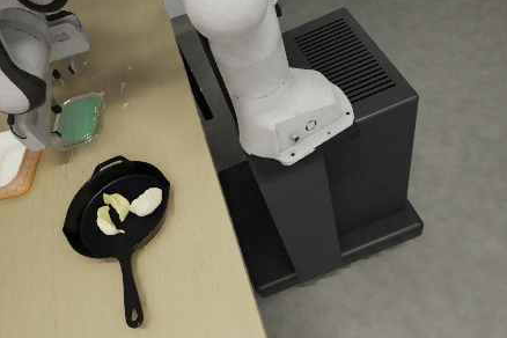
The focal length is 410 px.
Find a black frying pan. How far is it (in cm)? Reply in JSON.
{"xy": [123, 183], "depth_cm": 83.7}
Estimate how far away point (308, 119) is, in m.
0.718
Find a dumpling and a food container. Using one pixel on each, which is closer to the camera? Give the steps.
Dumpling: at (140, 206), depth ≈ 76.5 cm
Food container: at (7, 175), depth ≈ 93.4 cm
Compare the depths: 76.5 < 93.4
Closer to the camera: dumpling
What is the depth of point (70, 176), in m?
0.893
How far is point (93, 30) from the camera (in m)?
1.189
